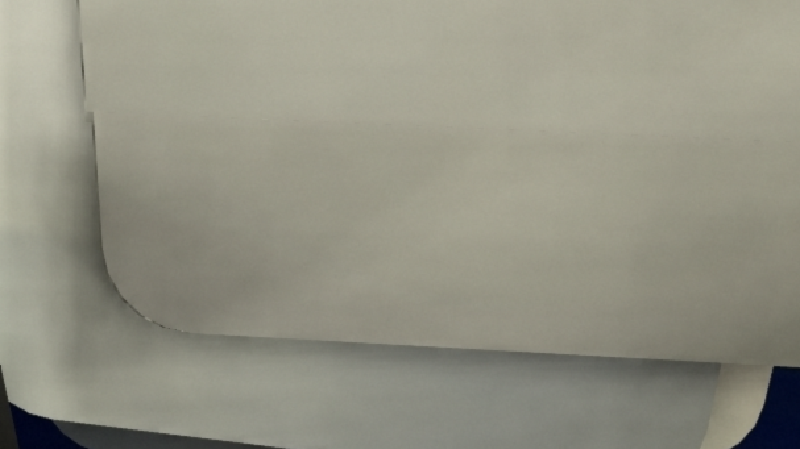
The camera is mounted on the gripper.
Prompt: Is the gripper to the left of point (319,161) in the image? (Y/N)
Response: N.

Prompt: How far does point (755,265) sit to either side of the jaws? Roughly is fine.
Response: Around 0.02 m to the right.

